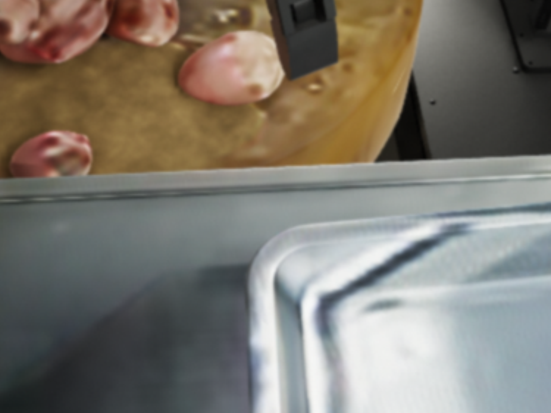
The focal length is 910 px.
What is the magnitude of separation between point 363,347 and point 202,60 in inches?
16.02

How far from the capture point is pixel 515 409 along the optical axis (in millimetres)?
491

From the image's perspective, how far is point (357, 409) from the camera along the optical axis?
1.604ft

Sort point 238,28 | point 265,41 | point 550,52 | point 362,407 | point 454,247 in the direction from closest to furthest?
point 362,407, point 454,247, point 265,41, point 238,28, point 550,52

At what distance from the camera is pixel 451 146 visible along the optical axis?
1.309m

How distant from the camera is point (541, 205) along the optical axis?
0.526 m

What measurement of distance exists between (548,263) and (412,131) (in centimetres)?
88.5

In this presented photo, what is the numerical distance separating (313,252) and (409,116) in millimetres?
943

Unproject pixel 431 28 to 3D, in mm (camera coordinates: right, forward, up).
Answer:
(250, 1447, 286)

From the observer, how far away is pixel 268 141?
81.9cm

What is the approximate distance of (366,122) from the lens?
2.905 feet

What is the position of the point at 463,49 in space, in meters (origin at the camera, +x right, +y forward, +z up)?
(0.297, 1.423, 0.249)

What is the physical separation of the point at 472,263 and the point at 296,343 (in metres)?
0.116

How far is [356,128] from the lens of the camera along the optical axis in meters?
0.870

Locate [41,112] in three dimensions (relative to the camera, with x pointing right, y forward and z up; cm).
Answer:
(-21.2, 83.2, 8.5)

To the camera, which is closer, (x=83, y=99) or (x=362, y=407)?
(x=362, y=407)

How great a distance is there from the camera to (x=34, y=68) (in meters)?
0.863

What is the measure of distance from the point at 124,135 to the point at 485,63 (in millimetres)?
765

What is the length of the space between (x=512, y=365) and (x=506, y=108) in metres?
0.907

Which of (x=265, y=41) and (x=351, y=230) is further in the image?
(x=265, y=41)

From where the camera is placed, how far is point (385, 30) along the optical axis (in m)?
0.905

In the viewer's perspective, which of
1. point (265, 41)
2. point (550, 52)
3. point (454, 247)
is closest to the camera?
point (454, 247)
